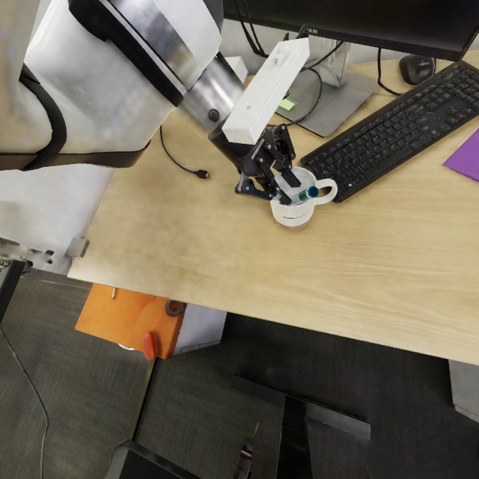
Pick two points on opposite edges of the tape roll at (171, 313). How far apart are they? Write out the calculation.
Real size ≈ 6.9 cm
Edges: (164, 306), (184, 311)
Apparent size = sqrt((184 - 164)^2 + (311 - 306)^2) = 21 px
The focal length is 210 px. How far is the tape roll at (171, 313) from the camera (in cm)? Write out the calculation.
Distance = focal length * real size / apparent size = 210 * 6.9 / 21 = 69.0 cm
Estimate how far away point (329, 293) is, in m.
0.416
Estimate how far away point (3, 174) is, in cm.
47.0
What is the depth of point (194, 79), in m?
0.187
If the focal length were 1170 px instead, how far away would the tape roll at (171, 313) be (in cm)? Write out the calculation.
Distance = focal length * real size / apparent size = 1170 * 6.9 / 21 = 384.4 cm
